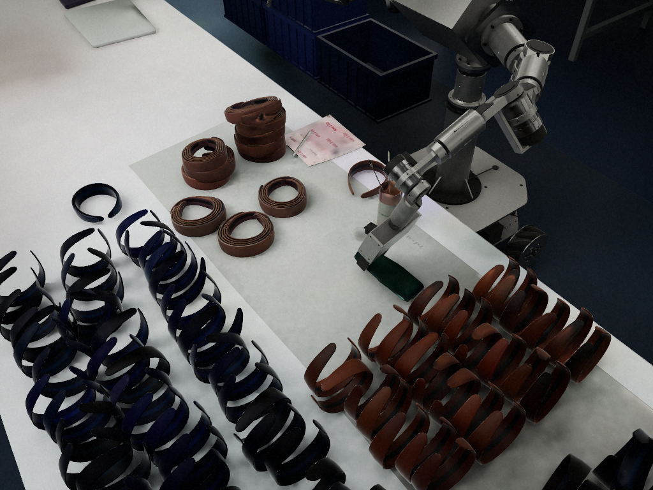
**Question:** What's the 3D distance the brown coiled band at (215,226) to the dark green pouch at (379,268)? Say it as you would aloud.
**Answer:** Forty-six centimetres.

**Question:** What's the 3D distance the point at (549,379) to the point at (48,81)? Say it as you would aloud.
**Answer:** Two hundred one centimetres.

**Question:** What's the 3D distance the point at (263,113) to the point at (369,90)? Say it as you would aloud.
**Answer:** One hundred sixty-four centimetres.

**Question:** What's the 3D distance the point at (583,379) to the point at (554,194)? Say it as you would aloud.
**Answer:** One hundred seventy-four centimetres.

